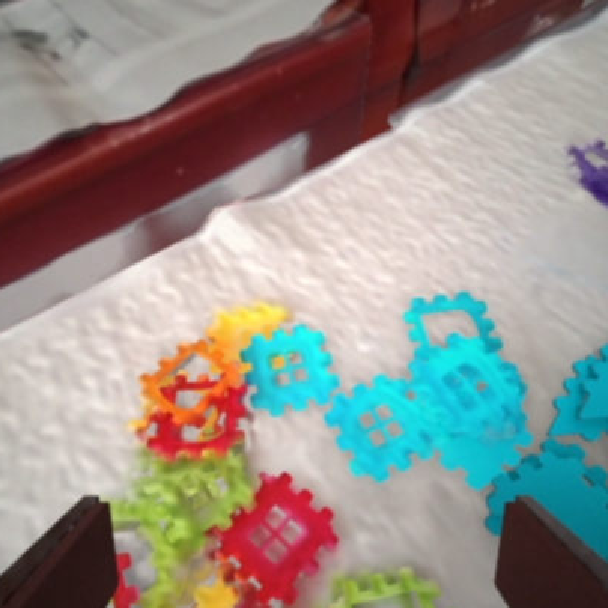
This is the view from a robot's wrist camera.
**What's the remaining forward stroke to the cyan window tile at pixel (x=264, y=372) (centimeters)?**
14.8 centimeters

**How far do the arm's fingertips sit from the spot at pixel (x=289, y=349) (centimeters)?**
15.8 centimeters

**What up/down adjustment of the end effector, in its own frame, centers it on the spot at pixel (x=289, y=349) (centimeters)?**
Up: 1.6 centimeters

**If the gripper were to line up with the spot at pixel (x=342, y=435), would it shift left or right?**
Right

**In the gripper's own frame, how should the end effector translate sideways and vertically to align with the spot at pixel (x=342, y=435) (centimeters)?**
Right: 2.4 centimeters, down: 2.7 centimeters

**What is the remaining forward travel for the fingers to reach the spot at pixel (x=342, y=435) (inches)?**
4.9 inches

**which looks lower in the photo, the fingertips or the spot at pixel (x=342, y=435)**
The fingertips

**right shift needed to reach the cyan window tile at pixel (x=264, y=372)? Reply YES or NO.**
NO

